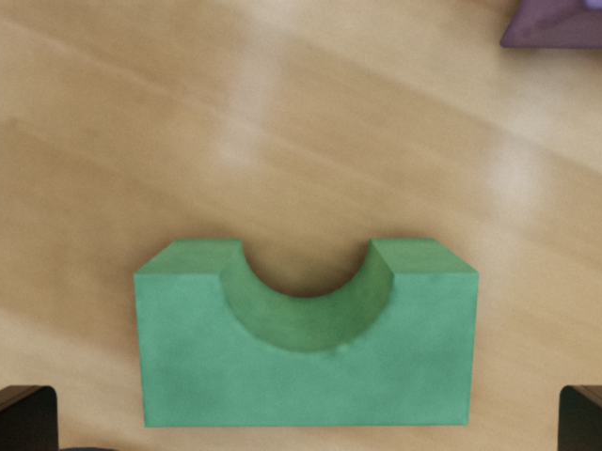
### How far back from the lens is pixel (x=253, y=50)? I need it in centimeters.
12.2

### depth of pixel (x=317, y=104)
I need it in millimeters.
125

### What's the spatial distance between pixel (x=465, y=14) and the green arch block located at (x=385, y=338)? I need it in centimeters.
8.7

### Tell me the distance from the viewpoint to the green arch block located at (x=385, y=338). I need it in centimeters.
9.8

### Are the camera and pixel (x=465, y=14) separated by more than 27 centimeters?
No

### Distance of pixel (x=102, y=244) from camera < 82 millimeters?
No

